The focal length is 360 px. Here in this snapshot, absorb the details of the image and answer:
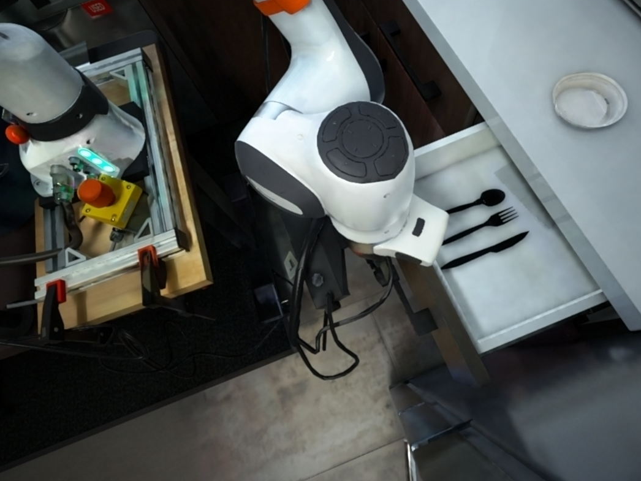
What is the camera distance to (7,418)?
4.484ft

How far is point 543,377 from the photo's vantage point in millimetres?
433

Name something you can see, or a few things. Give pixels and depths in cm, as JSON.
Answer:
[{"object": "black knife", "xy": [505, 246], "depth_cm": 59.0}, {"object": "white round dish", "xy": [595, 109], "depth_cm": 48.4}, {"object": "small black utensil", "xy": [487, 199], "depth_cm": 60.9}]

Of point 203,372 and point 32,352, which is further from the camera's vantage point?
point 32,352

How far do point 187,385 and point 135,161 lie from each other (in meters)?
0.925

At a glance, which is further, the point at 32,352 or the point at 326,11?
the point at 32,352

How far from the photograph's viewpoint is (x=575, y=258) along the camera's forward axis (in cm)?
57.0

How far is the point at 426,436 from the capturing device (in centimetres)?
39.0

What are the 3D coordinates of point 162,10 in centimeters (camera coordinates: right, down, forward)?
(-46.3, -68.0, 105.2)

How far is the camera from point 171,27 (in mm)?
1103

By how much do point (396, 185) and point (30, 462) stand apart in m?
1.701

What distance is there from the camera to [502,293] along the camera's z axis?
0.571 m

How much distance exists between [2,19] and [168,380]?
1182mm

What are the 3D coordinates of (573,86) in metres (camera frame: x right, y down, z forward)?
(0.371, -0.225, 0.501)

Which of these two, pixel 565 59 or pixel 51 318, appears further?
pixel 51 318

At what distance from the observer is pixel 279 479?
1.173 m

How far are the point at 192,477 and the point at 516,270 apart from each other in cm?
122.1

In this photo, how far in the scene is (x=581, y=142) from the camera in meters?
0.475
